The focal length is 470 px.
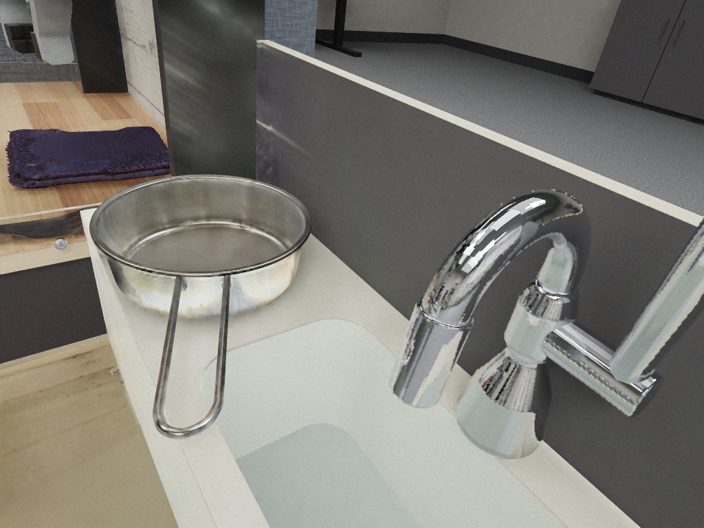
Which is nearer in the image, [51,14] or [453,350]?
[453,350]

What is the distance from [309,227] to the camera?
0.221 metres

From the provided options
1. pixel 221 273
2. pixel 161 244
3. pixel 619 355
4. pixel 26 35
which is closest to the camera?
pixel 619 355

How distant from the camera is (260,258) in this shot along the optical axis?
24.5 centimetres

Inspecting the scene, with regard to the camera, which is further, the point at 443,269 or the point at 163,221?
the point at 163,221

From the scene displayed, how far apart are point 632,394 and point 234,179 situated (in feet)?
0.691

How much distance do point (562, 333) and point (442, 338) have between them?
0.051 m

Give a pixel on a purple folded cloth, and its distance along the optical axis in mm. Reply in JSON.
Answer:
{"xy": [91, 156], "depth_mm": 356}

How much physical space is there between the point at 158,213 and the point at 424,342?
0.192 meters

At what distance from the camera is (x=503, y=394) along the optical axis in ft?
0.493

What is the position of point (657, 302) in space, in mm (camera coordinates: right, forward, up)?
(67, 102, -8)

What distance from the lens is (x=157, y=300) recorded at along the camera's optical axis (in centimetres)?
19.3

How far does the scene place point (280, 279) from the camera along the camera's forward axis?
210mm

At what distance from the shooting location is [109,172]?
1.120ft

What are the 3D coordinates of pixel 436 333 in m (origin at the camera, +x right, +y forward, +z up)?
(0.019, 0.103, -0.015)

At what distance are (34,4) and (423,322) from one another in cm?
30.8

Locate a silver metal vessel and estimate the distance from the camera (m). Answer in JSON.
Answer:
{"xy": [252, 254], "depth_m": 0.247}

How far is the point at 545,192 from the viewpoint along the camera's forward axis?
0.107 meters

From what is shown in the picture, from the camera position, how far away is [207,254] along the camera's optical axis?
24.2 cm
